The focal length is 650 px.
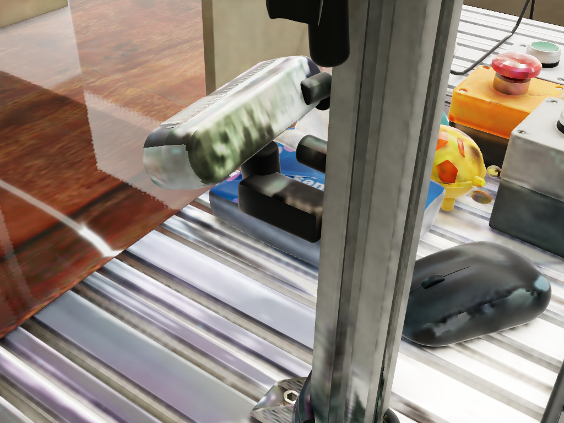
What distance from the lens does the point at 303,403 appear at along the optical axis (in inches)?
12.23

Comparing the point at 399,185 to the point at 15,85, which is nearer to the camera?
the point at 399,185

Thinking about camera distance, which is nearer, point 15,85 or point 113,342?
point 113,342

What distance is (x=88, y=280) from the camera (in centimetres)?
43.5

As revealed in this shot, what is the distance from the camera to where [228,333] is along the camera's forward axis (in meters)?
0.400

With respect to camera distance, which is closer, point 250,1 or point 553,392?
point 553,392

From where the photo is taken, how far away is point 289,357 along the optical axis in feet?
1.265

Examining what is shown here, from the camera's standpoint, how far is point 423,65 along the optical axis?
19.2 cm

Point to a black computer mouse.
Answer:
(497, 286)

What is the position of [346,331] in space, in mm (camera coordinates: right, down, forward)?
(28, 52, 281)

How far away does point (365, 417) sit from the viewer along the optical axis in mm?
290

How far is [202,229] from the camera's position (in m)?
0.483

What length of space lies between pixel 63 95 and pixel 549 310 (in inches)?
19.36

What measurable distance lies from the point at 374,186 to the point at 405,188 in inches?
0.42

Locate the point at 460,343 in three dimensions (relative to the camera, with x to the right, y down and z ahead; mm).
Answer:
(110, 82, 398)

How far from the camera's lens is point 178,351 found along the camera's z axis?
403 millimetres

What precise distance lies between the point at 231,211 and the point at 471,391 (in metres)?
0.205

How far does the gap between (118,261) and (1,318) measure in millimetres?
84
